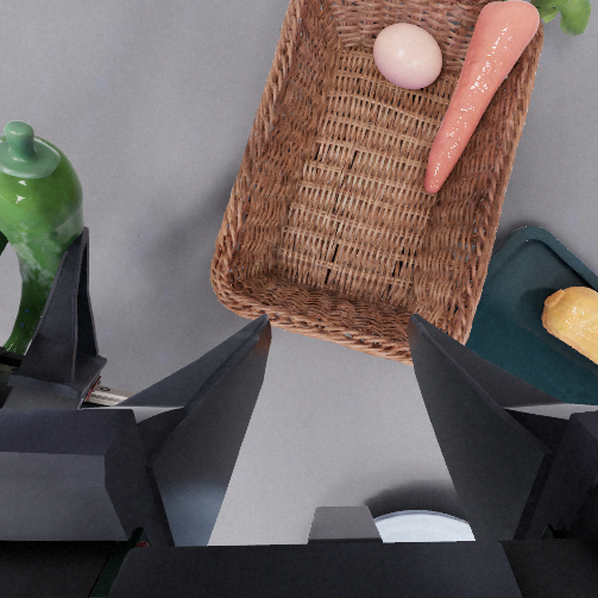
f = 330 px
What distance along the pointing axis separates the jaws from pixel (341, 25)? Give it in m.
0.25 metres

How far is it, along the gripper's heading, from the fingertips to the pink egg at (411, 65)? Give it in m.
0.21 metres

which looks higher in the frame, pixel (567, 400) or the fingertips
the fingertips

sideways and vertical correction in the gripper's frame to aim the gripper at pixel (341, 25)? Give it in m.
0.01 metres to the right / 0.14 metres up

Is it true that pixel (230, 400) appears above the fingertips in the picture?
no

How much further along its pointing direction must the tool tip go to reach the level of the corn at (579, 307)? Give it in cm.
11 centimetres

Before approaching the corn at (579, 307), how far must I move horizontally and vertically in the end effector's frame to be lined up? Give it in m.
0.19 metres to the right / 0.06 metres down

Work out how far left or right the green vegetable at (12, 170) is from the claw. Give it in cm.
11 centimetres to the left

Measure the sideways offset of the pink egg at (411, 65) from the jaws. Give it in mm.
62 millimetres to the right

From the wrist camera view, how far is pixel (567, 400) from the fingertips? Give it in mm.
275 millimetres

